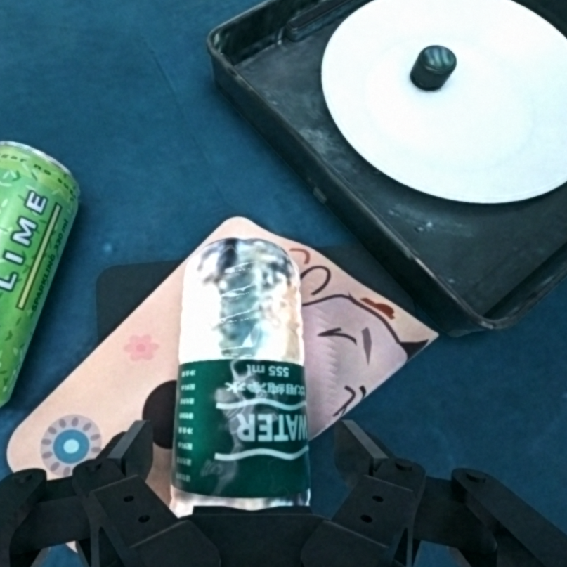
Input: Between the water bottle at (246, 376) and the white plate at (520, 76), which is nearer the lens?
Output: water bottle
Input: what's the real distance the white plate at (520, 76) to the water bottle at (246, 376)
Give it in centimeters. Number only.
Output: 34.1
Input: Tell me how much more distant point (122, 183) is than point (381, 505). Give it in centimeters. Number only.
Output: 16.0
